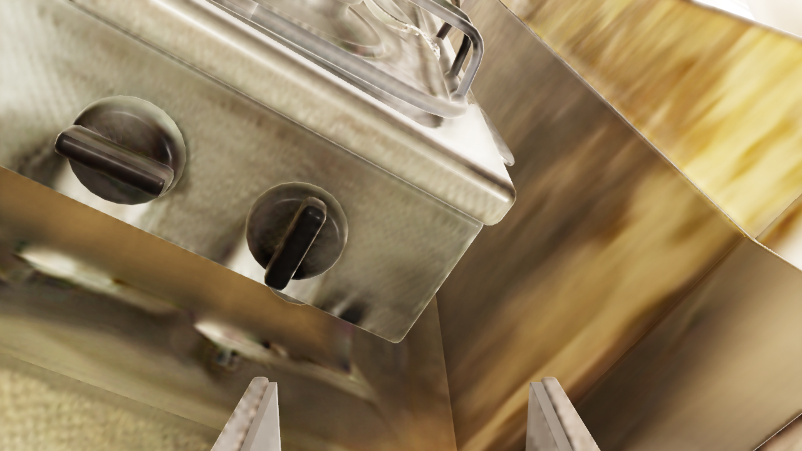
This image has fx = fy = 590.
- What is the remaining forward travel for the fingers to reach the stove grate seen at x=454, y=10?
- Approx. 160 millimetres
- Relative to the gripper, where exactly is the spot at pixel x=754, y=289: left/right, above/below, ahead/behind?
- Right 118 millimetres, then up 23 millimetres, then forward 45 millimetres
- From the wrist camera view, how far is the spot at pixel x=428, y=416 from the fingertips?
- Approx. 133 millimetres
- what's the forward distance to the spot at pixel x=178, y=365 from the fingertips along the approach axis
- Approx. 67 millimetres
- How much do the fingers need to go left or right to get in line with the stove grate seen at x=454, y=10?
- Right 25 millimetres
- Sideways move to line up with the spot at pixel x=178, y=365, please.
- Left 87 millimetres
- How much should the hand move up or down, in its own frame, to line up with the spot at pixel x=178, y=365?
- Down 17 millimetres
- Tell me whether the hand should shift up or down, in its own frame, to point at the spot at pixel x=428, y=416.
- Down
